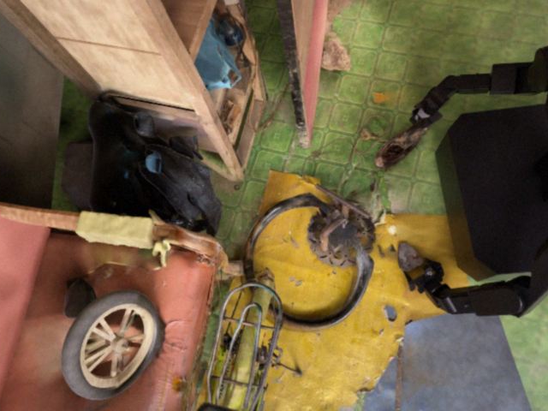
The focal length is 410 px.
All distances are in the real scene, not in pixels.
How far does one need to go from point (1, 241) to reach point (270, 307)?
93.2 centimetres

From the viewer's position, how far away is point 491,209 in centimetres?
144.0

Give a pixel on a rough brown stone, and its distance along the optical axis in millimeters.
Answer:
(332, 54), 1944 millimeters

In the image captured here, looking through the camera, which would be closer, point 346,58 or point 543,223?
point 543,223

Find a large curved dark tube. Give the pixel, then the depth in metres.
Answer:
(362, 278), 1.559 metres

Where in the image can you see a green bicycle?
(243,353)

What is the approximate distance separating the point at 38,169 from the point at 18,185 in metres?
0.158

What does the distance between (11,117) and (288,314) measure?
4.656 ft

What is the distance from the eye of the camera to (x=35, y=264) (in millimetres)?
1310

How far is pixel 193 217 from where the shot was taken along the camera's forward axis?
52.95 inches

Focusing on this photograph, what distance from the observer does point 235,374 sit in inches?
43.21

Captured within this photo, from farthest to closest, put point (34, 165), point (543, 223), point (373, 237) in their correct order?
1. point (34, 165)
2. point (373, 237)
3. point (543, 223)

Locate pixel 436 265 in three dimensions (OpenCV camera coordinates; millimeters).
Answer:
(617, 230, 1574)

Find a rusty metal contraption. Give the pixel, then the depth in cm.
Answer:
[330,241], 160.3 cm

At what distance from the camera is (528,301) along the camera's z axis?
3.834 feet

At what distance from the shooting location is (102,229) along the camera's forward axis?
1152 millimetres

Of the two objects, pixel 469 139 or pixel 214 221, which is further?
pixel 469 139

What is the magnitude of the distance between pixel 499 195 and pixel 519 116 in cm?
32.2

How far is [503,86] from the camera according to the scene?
1.458 metres

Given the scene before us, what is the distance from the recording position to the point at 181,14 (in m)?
1.122

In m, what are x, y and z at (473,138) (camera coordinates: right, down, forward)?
(0.733, -0.247, 1.524)
